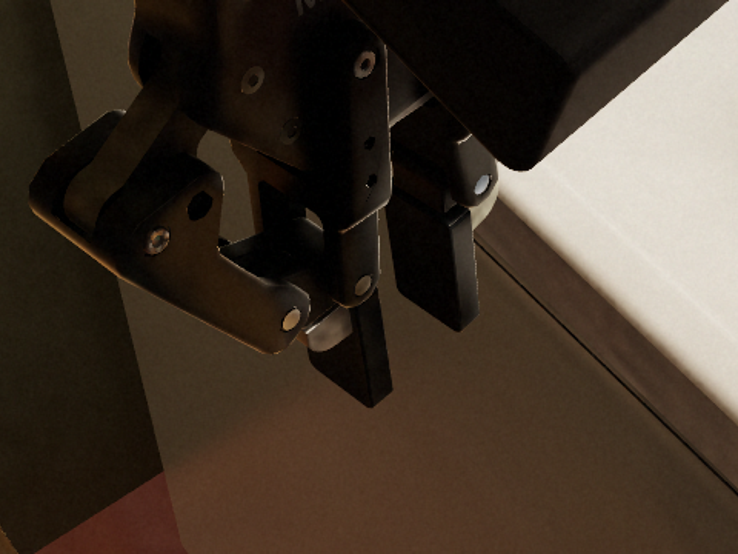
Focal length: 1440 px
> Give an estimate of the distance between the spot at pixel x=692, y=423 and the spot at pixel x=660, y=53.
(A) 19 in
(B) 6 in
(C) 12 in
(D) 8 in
C
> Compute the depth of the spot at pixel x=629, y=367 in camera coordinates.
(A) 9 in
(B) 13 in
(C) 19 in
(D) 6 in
C
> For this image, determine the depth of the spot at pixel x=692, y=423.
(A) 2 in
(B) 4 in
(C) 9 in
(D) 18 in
D
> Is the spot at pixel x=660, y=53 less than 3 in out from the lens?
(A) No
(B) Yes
A
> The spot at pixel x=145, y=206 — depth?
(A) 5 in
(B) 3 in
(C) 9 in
C
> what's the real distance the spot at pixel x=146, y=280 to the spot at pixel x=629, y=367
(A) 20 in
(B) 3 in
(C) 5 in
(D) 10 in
D
